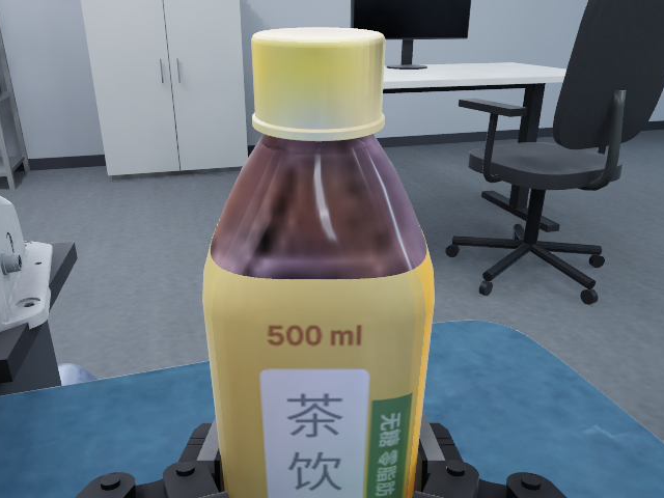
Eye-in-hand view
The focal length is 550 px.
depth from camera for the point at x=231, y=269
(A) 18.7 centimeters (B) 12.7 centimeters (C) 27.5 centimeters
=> B
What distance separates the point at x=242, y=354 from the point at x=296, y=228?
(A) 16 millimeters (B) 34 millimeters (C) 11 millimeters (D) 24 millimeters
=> B
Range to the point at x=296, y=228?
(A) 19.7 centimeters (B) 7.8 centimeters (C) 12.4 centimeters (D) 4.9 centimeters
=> C
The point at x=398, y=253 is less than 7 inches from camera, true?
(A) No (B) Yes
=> B
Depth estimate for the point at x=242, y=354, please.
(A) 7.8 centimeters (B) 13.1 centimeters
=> B
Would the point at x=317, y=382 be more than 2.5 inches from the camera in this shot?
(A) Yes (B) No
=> A
